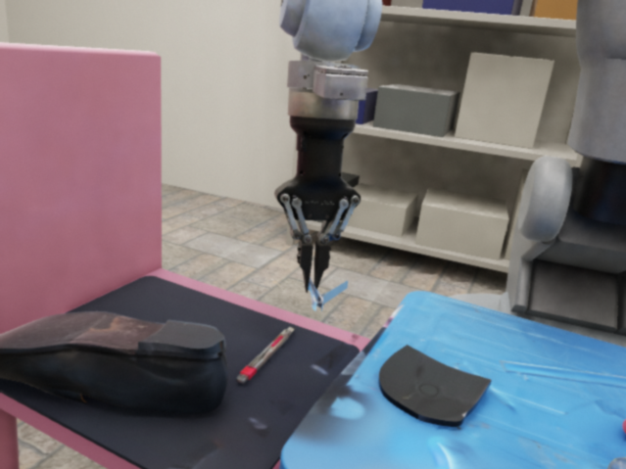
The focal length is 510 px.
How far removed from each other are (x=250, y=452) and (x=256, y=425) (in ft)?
0.120

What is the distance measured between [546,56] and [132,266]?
1.879 meters

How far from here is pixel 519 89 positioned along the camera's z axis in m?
1.759

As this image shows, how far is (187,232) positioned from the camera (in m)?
2.161

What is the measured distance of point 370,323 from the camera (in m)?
1.586

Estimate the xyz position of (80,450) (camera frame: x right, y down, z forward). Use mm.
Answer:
(-224, 209, 489)

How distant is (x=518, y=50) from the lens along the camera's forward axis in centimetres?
203.1

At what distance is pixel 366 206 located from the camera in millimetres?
2054

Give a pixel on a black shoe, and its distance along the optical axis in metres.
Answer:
(181,359), 0.486 metres

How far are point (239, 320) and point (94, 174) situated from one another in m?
0.271

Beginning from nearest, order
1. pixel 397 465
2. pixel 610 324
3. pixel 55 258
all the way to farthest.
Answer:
pixel 397 465, pixel 55 258, pixel 610 324

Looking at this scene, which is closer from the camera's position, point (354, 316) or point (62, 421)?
point (62, 421)

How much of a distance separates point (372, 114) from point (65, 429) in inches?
71.12

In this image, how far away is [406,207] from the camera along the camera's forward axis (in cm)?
200.7

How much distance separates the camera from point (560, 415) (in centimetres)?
50.6

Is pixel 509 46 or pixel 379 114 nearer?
pixel 379 114

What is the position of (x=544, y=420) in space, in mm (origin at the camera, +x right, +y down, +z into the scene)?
(227, 183, 496)

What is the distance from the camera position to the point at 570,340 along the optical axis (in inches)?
25.69
